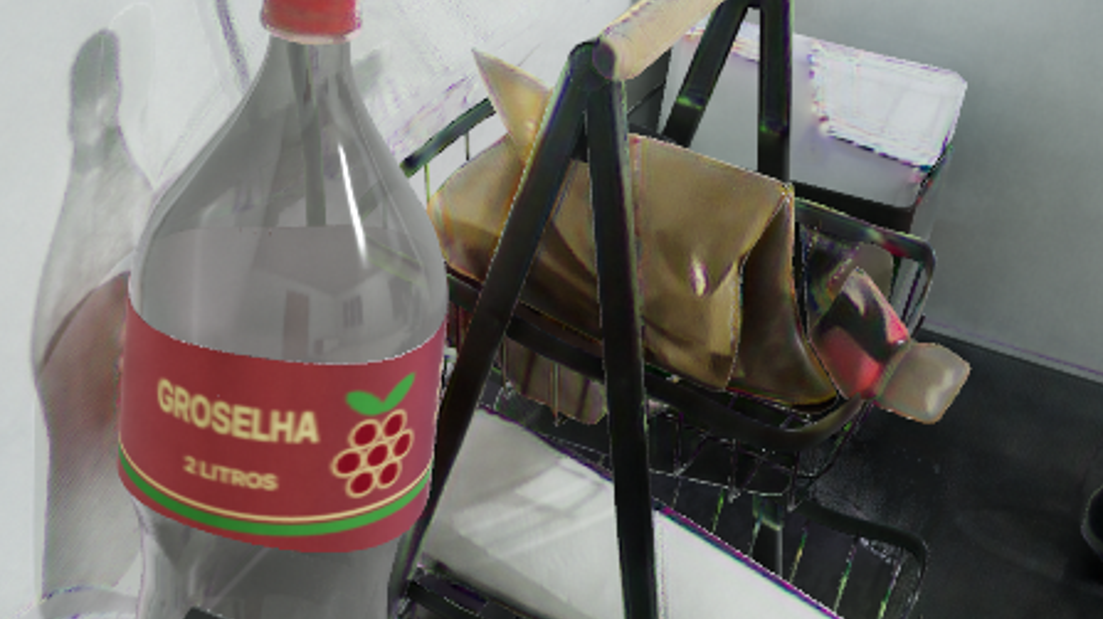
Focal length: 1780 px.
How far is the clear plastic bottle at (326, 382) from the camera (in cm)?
64.6
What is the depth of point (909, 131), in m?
0.986
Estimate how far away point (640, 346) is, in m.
0.627
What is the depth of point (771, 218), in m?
0.635
